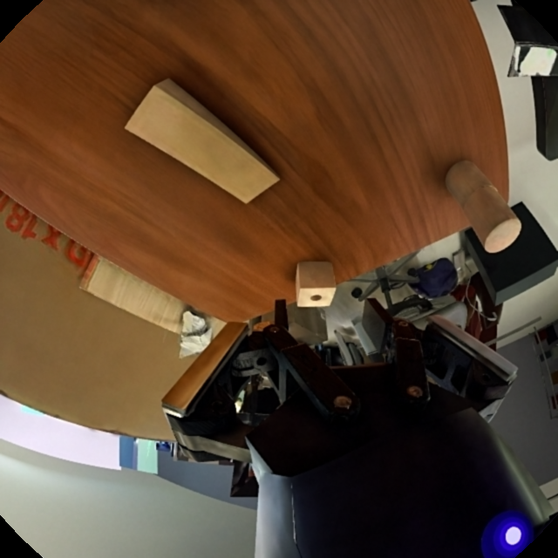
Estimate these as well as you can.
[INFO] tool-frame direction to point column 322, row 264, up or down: up
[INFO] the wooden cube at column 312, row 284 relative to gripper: left by 0.2 in, up by 0.2 in and forward by 1.3 in
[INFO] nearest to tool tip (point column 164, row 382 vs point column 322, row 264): point column 322, row 264
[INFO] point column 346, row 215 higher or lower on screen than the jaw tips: higher
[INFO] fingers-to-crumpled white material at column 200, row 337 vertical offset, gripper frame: down by 3.6 in
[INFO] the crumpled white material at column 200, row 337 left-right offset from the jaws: left by 5.1 in
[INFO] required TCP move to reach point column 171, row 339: left by 6.3 in, down by 3.3 in and forward by 3.3 in
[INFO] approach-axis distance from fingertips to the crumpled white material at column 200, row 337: 4.2 in
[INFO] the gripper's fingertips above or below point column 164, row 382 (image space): above
